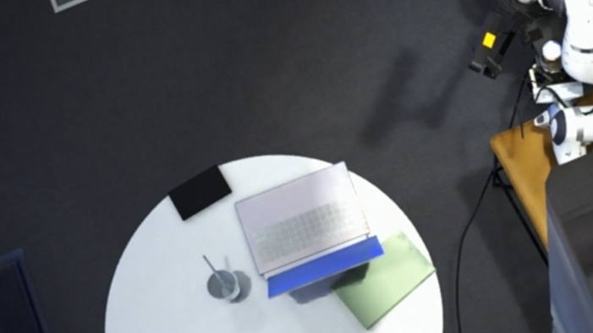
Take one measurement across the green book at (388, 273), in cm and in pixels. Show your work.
True span ~ 23.3 cm
Edge pixels: (348, 309), (417, 249)
Span in pixels = sqrt((417 - 348)**2 + (309 - 249)**2) = 91 px
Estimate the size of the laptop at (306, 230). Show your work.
True span ~ 30.8 cm
Edge pixels: (251, 252), (361, 209)
Span in pixels = sqrt((361 - 251)**2 + (252 - 209)**2) = 118 px
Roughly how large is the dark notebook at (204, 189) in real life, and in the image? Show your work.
True span ~ 14.9 cm
Edge pixels: (175, 207), (224, 178)
Span in pixels = sqrt((224 - 175)**2 + (207 - 178)**2) = 57 px
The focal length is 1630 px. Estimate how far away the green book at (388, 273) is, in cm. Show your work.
Distance = focal length * true span / span in pixels = 1630 * 23.3 / 91 = 417.4 cm
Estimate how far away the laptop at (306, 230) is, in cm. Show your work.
Distance = focal length * true span / span in pixels = 1630 * 30.8 / 118 = 425.5 cm
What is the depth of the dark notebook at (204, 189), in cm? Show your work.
Distance = focal length * true span / span in pixels = 1630 * 14.9 / 57 = 426.1 cm
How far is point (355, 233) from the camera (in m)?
4.219
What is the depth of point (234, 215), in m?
4.276
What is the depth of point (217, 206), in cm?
428.5
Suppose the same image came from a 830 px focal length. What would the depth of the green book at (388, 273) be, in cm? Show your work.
Distance = focal length * true span / span in pixels = 830 * 23.3 / 91 = 212.5 cm
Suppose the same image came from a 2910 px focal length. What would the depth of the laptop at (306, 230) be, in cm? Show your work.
Distance = focal length * true span / span in pixels = 2910 * 30.8 / 118 = 759.6 cm
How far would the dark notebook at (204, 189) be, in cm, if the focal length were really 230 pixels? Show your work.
Distance = focal length * true span / span in pixels = 230 * 14.9 / 57 = 60.1 cm
